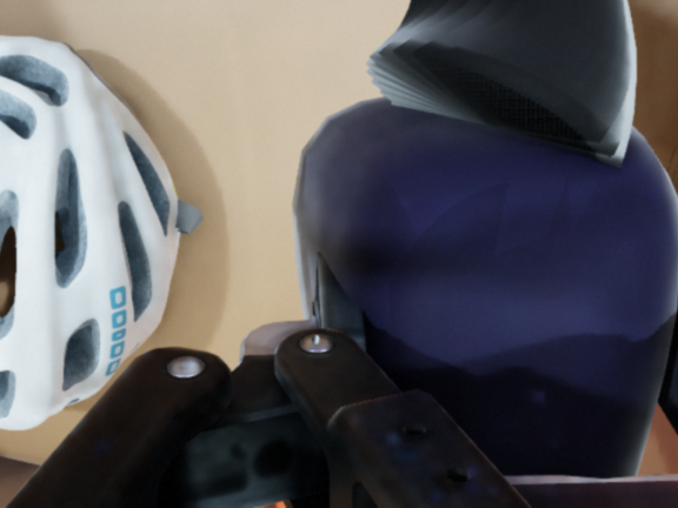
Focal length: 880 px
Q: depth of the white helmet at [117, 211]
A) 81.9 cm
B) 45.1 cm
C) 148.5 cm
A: B
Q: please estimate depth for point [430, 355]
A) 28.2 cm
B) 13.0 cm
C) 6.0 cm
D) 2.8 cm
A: B
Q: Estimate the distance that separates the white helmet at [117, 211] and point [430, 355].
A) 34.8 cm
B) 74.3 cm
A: A
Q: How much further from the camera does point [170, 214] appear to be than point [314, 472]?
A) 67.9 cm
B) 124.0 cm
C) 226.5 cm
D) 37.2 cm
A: D
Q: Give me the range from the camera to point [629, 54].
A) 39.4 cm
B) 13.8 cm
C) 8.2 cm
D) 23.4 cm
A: B
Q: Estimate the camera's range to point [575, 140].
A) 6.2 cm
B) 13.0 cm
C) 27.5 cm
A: B
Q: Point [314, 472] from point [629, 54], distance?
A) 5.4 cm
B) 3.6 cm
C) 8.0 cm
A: C
